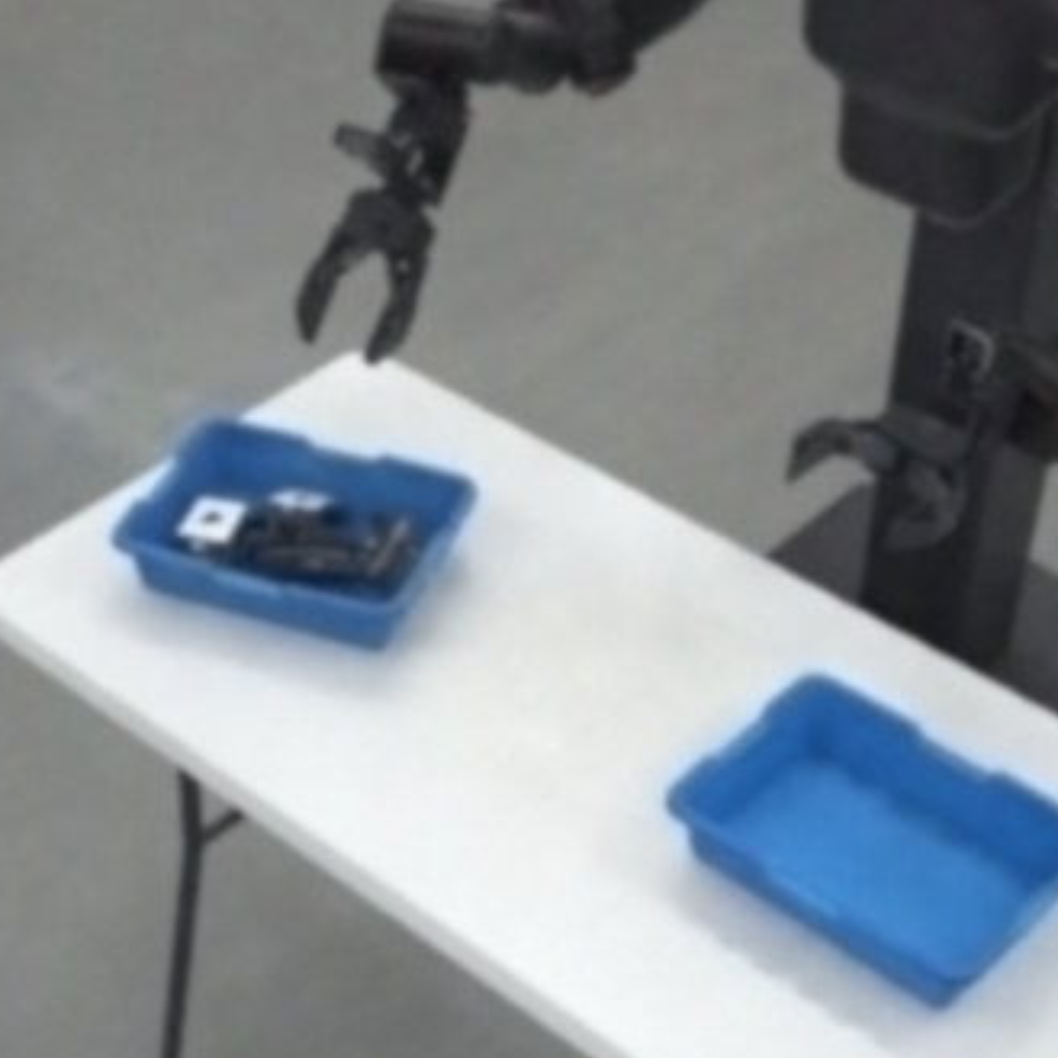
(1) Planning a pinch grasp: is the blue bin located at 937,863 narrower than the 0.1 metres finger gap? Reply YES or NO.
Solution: NO
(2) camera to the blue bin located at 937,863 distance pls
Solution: Estimated at 2.01 metres.
